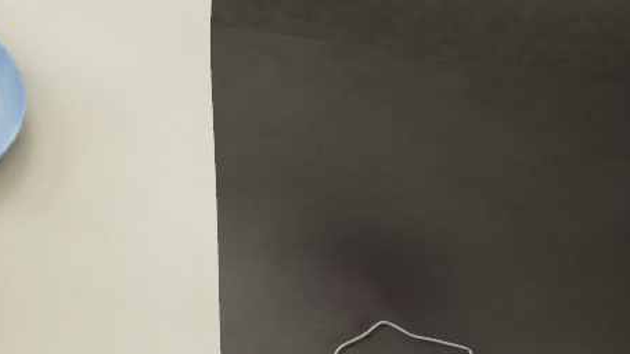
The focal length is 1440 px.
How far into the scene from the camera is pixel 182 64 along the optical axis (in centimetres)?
128.3

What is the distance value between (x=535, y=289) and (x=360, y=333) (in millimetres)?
307

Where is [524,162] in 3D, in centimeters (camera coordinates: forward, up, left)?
(240.2, 2.4, -34.1)

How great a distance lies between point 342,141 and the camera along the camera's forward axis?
2.328 metres

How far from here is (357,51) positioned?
2.459m

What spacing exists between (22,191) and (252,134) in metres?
1.144

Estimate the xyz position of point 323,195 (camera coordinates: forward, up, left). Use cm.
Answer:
(225.1, -2.9, -1.3)

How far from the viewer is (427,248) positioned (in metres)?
2.241

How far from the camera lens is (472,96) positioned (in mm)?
2465

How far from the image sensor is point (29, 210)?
1.145 m

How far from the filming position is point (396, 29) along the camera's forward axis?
2.515 m

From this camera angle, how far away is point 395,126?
237.8 centimetres

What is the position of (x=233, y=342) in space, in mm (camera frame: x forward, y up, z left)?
(2046, -235, 116)

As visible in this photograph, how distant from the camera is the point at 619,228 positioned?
7.768ft
